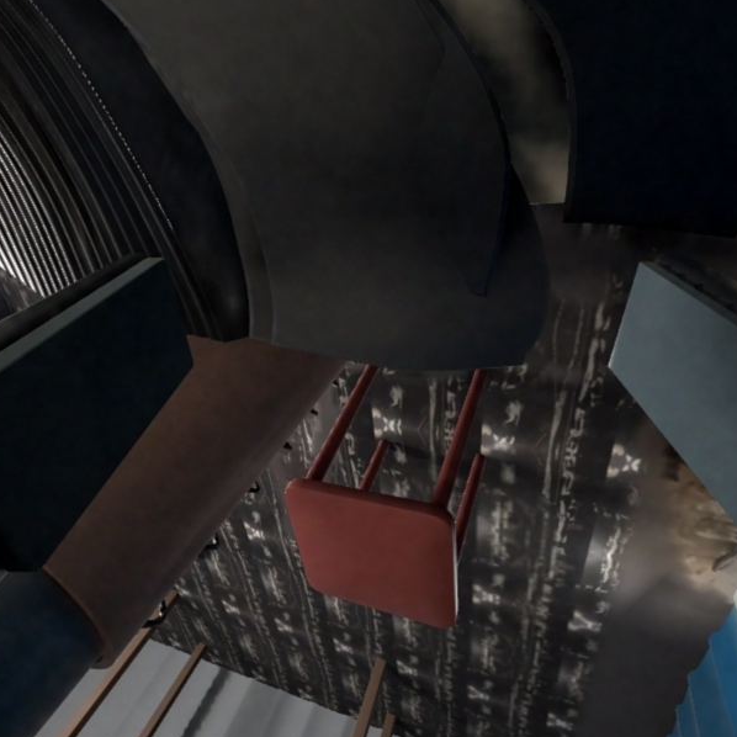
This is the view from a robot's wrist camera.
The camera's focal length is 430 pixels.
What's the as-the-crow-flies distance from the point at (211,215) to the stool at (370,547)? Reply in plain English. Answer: The actual distance between the point at (211,215) and the stool at (370,547) is close to 74.4 centimeters.
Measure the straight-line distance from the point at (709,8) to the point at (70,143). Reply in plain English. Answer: Between the point at (709,8) and the point at (70,143), the distance is 12.5 centimeters.
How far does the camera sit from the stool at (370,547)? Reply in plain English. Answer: The z-distance from the camera to the stool at (370,547) is 76.1 centimeters.
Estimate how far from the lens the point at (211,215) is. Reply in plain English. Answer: The z-distance from the camera to the point at (211,215) is 10.3 centimeters.
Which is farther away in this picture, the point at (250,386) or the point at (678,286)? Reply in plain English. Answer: Looking at the point at (250,386) and the point at (678,286), the one further back is the point at (250,386).
